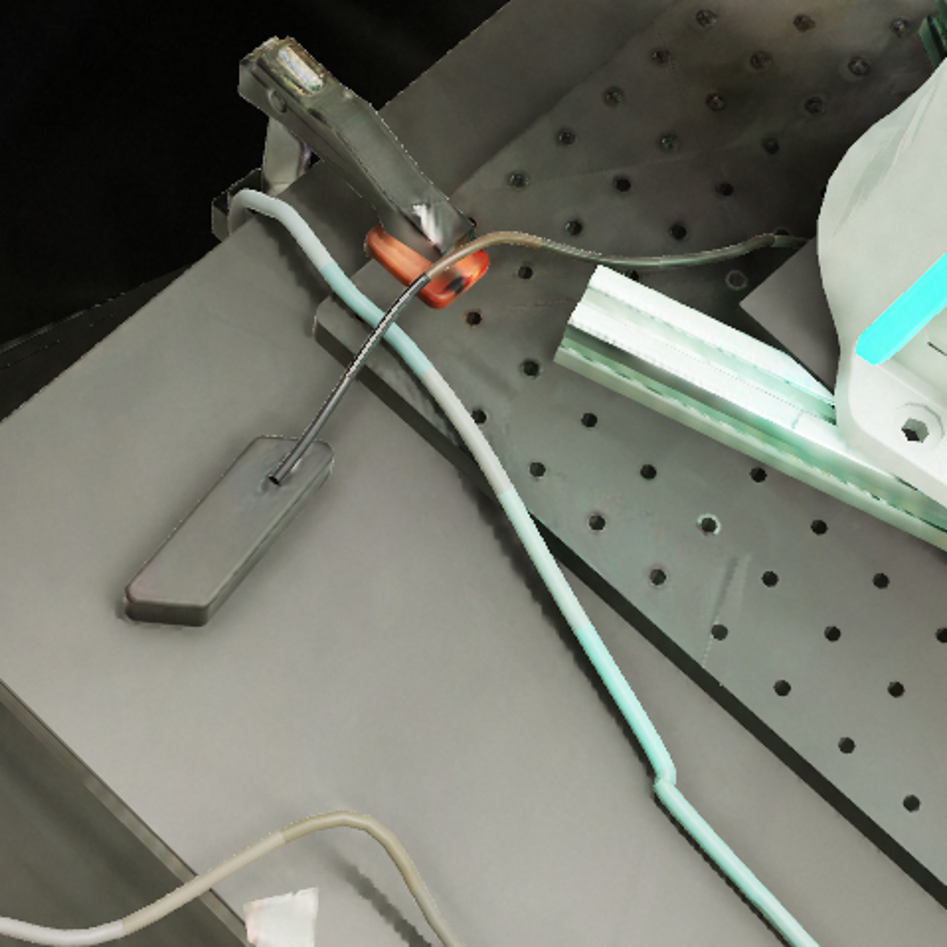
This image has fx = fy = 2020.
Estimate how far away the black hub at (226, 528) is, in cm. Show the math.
Real size ≈ 2.5 cm
Endpoints: (197, 504), (260, 557)
Apparent size = √((260 - 197)² + (557 - 504)²) = 82 px
Distance = focal length × real size / apparent size = 2020 × 2.5 / 82 = 61.6 cm
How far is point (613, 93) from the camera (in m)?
0.702
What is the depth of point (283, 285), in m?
0.668
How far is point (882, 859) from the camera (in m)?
0.609
